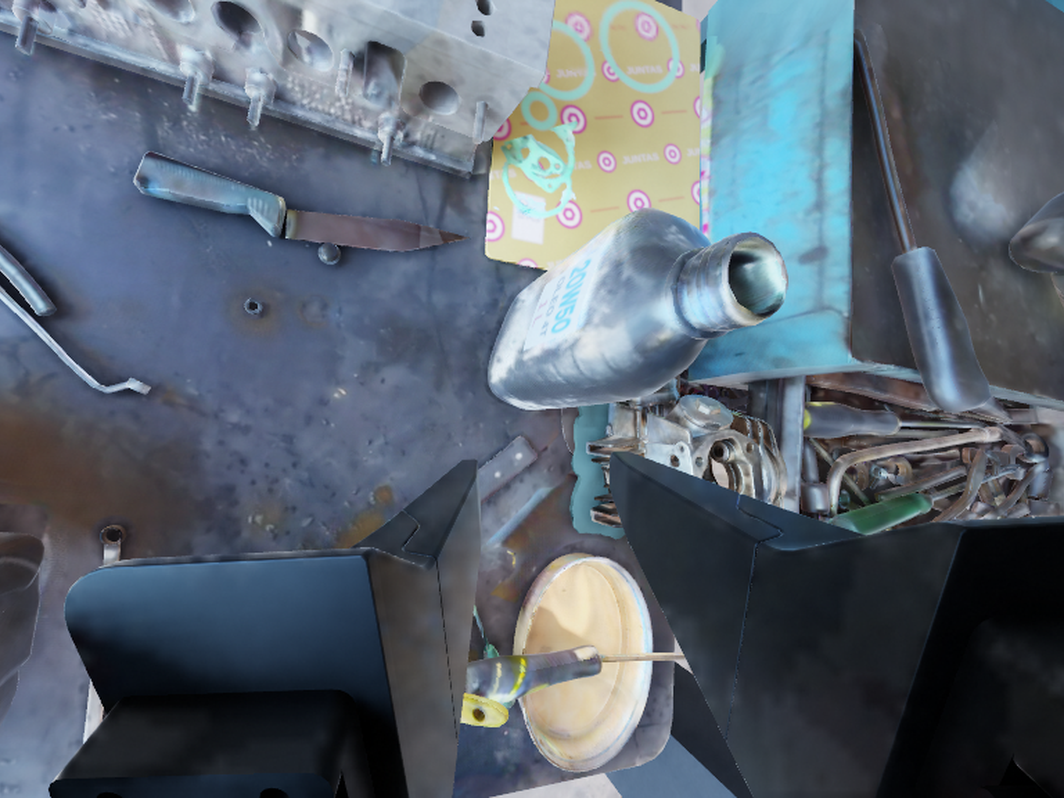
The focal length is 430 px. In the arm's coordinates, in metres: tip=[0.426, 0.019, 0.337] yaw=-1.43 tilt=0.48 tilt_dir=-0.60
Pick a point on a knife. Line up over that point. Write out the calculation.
Knife: at (184, 179)
Going straight down, the gripper lands at: (407, 439)
Error right in the image ≈ -0.144 m
Error up in the image ≈ 0.192 m
Image right, in the arm's axes = (cos(yaw), sin(yaw)) = (cos(-1.43), sin(-1.43)) = (0.140, -0.990)
Image up, in the arm's axes = (-sin(yaw), cos(yaw)) = (0.990, 0.140)
Move = error right × image right + error up × image up = -0.144 × (0.140, -0.990) + 0.192 × (0.990, 0.140) = (0.170, 0.169) m
Goal = tip + move = (0.426, 0.019) + (0.170, 0.169) = (0.596, 0.188) m
Distance to move = √(0.170² + 0.169²) = 0.240 m
Lined up before moving (within 0.02 m)? 0.240 ≥ 0.02, so no
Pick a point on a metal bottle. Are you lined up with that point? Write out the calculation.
Metal bottle: at (621, 302)
Going straight down, the gripper lands at: (407, 439)
Error right in the image ≈ 0.079 m
Error up in the image ≈ 0.065 m
Image right, in the arm's axes = (cos(yaw), sin(yaw)) = (cos(-1.43), sin(-1.43)) = (0.140, -0.990)
Image up, in the arm's axes = (-sin(yaw), cos(yaw)) = (0.990, 0.140)
Move = error right × image right + error up × image up = 0.079 × (0.140, -0.990) + 0.065 × (0.990, 0.140) = (0.075, -0.069) m
Goal = tip + move = (0.426, 0.019) + (0.075, -0.069) = (0.501, -0.050) m
Distance to move = √(0.075² + (-0.069)²) = 0.102 m
Lined up (within 0.02 m)? 0.102 ≥ 0.02, so no
